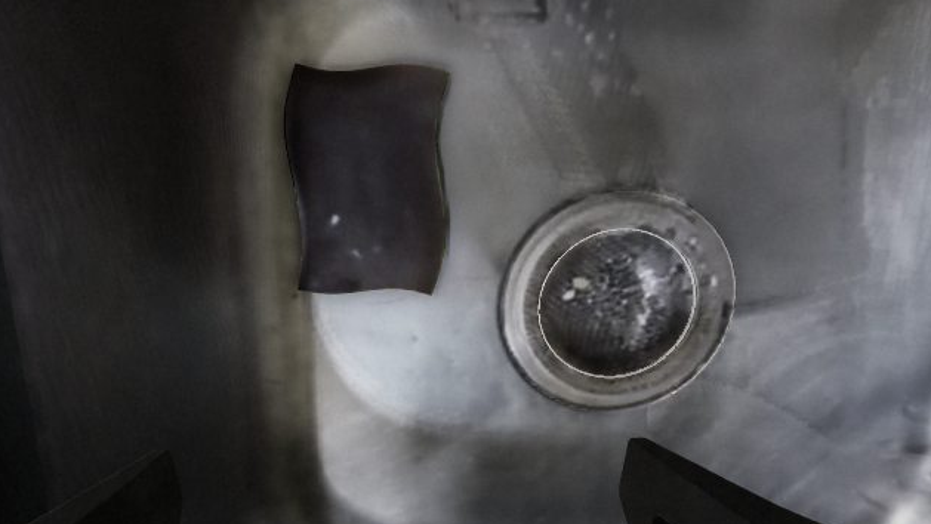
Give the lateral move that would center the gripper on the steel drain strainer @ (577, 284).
Taken left-right from the claw, the steel drain strainer @ (577, 284) is located 102 millimeters right.
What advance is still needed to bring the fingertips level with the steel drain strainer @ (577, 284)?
The along-axis distance from the fingertips to the steel drain strainer @ (577, 284) works out to 208 millimeters.
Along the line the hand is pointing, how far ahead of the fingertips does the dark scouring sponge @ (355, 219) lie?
In the pointing direction, the distance still to close between the jaws and the dark scouring sponge @ (355, 219) is 190 millimeters.
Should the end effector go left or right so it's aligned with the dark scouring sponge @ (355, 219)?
Measured against the claw, the dark scouring sponge @ (355, 219) lies left.
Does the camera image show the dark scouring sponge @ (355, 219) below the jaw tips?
Nope.
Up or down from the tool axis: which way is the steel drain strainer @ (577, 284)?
To aim directly at the steel drain strainer @ (577, 284), the end effector must shift, in its own frame, down.
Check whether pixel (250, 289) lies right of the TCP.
Nope
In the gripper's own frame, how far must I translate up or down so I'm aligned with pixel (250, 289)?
The TCP, moving up or down in the tool frame to center on pixel (250, 289), needs to go 42 millimeters down.
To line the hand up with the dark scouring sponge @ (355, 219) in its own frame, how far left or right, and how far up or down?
To center the dark scouring sponge @ (355, 219) on the tool axis, the gripper moves 17 millimeters left and 11 millimeters down.
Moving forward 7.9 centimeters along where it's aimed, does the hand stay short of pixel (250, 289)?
Yep
